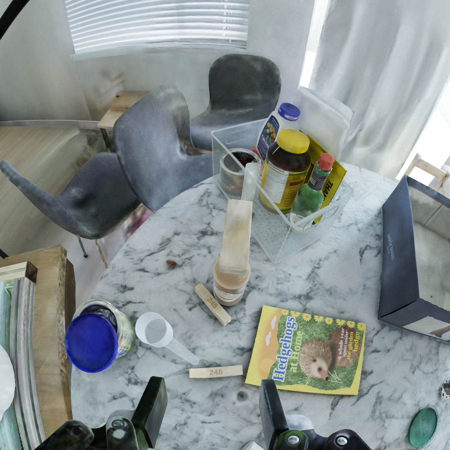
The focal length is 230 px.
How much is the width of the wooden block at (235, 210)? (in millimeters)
25 millimeters

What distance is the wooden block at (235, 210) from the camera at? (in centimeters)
22.9 centimeters

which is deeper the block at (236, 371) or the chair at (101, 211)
The chair

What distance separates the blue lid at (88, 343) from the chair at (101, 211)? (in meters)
0.702 meters

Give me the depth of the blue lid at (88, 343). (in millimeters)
255 millimeters

